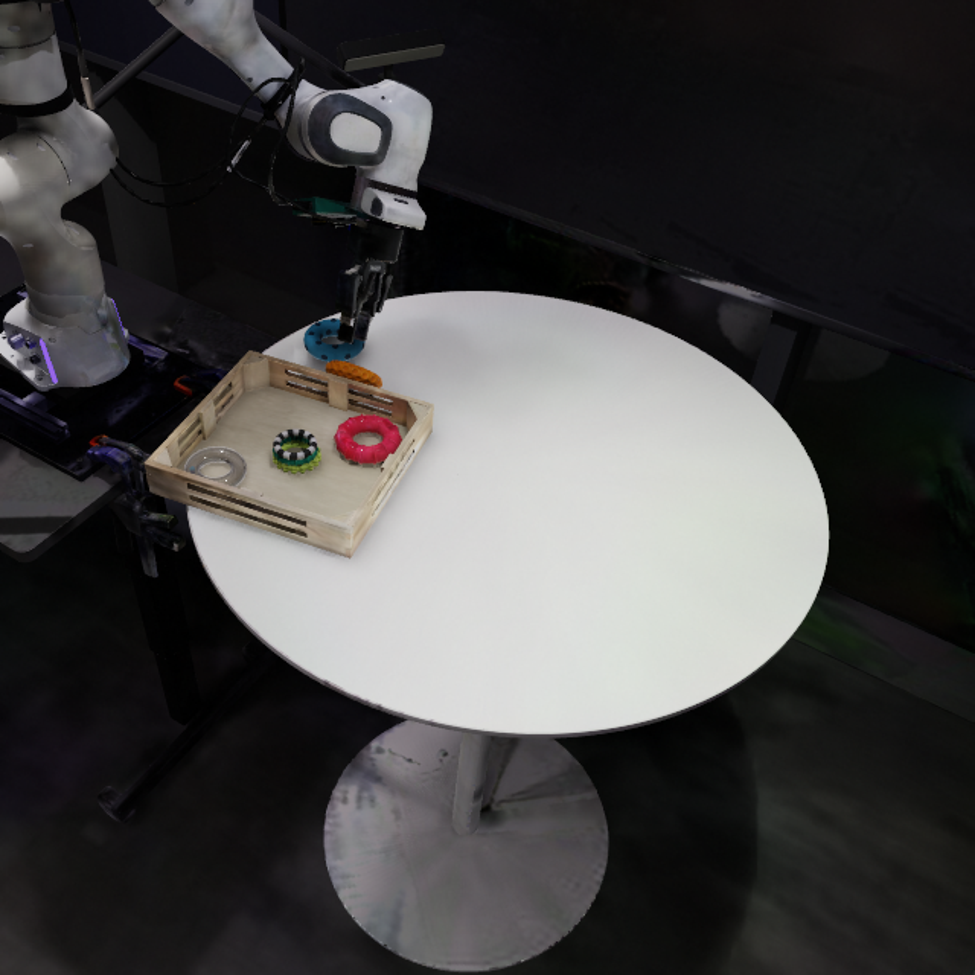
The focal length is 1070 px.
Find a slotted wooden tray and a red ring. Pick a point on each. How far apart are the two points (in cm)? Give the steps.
Slotted wooden tray: at (311, 497), depth ≈ 146.0 cm
Red ring: at (380, 453), depth ≈ 150.5 cm
Offset in the image plane ≈ 10.9 cm
Depth offset = 150.5 − 146.0 = 4.5 cm
Straight-line distance = √(offset in the image plane² + depth offset²) = √(10.9² + 4.5²) = 11.8 cm
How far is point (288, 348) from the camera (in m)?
1.709
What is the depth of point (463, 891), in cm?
216.3
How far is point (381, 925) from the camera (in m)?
2.099
